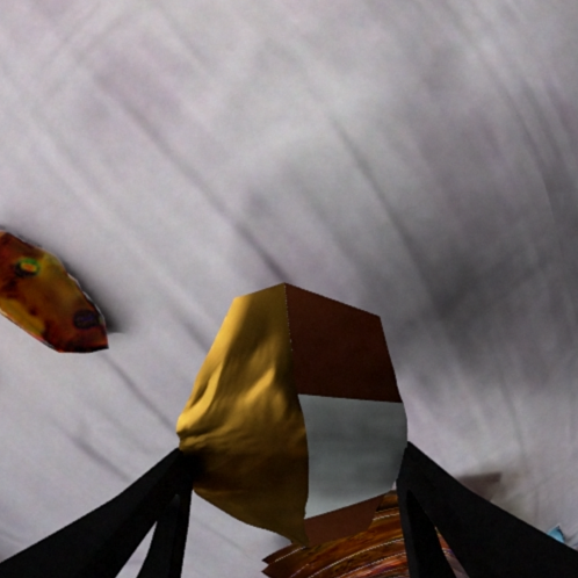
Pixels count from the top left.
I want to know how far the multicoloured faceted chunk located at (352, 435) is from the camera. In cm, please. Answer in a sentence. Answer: In camera coordinates, the multicoloured faceted chunk located at (352, 435) has a depth of 9.5cm.
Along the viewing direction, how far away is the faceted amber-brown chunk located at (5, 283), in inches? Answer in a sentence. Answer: The range from the camera to the faceted amber-brown chunk located at (5, 283) is 5.3in.
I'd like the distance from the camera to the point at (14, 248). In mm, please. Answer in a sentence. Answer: From the viewpoint of this photo, the point at (14, 248) is 144mm away.
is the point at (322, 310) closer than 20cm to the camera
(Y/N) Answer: Y.
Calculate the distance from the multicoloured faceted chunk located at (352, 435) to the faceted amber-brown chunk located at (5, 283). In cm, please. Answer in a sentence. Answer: The Euclidean distance from the multicoloured faceted chunk located at (352, 435) to the faceted amber-brown chunk located at (5, 283) measures 15.5cm.
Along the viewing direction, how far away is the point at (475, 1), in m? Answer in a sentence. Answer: The distance from the camera to the point at (475, 1) is 0.114m.
